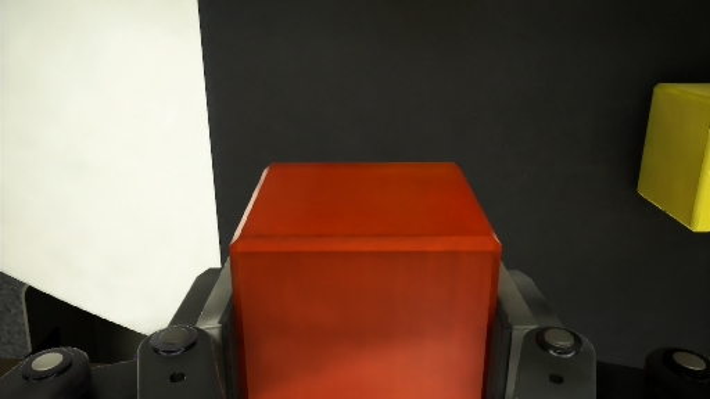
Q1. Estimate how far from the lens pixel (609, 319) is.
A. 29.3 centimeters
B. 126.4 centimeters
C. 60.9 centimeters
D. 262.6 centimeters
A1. A

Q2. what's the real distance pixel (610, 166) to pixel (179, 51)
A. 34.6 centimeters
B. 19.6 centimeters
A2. B

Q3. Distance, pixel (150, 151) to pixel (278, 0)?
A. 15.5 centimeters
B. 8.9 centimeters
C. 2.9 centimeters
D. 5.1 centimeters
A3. B

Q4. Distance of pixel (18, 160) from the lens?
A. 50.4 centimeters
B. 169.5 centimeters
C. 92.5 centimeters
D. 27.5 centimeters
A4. D

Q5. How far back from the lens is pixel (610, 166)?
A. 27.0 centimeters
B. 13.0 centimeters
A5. A

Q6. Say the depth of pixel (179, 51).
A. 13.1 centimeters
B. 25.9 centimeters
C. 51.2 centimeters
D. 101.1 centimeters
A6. B

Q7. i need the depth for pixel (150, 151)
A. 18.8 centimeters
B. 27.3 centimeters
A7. B

